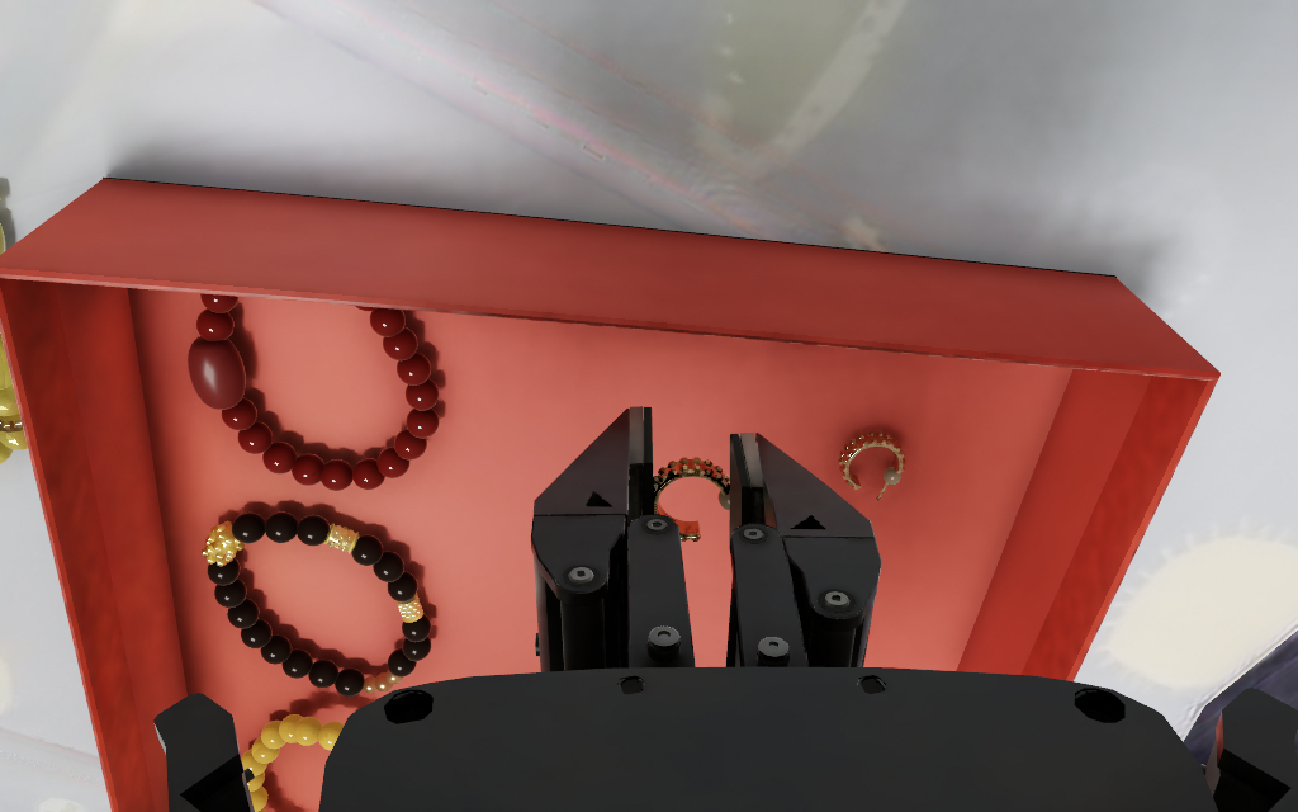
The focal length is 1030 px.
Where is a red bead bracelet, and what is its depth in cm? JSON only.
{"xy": [219, 355], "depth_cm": 23.8}
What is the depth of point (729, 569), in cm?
29.5
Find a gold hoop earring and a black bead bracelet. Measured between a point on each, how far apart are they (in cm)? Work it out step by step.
Gold hoop earring: pixel (664, 477), depth ≈ 19.9 cm
Black bead bracelet: pixel (326, 674), depth ≈ 29.7 cm
Offset across the image ≈ 11.5 cm
Depth offset = 29.7 - 19.9 = 9.8 cm
Straight-line distance = sqrt(offset across the image^2 + depth offset^2) = sqrt(11.5^2 + 9.8^2) = 15.1 cm
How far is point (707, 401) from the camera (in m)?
0.265
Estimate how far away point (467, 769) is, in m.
0.087
